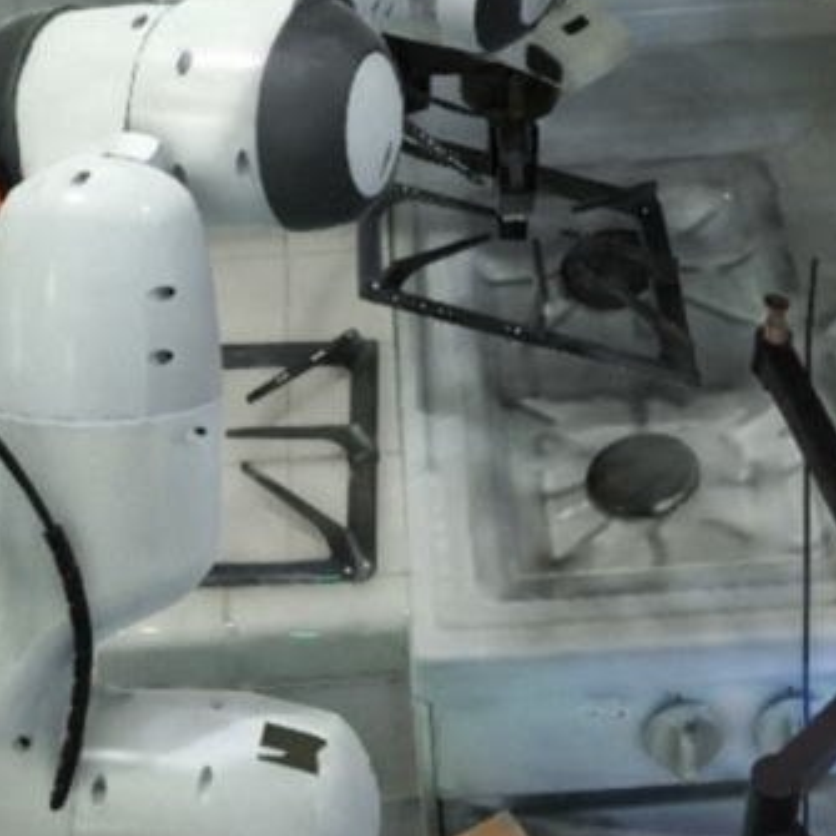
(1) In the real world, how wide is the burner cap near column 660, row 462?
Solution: 8 cm
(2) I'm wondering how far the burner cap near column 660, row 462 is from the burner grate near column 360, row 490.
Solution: 21 cm
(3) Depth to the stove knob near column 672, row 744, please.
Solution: 147 cm
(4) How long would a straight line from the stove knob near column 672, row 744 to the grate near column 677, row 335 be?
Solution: 29 cm
